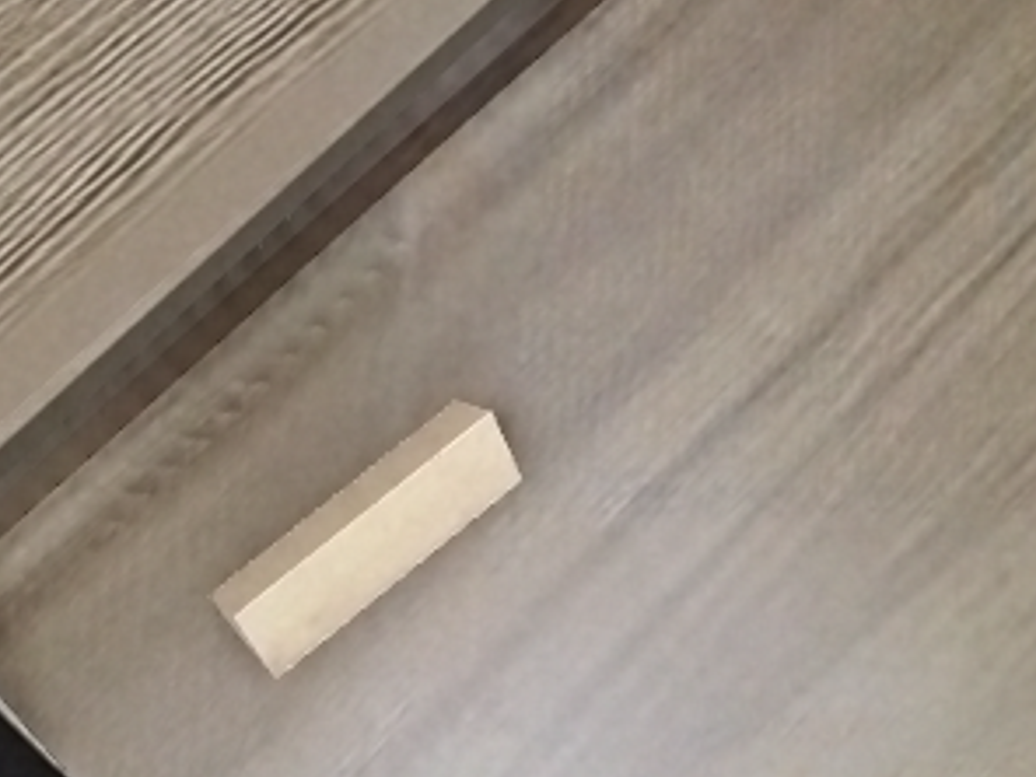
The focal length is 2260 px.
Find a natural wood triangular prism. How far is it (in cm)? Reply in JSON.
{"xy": [281, 603], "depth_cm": 51.4}
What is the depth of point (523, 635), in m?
0.54
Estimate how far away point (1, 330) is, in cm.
40.9
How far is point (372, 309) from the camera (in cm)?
55.5
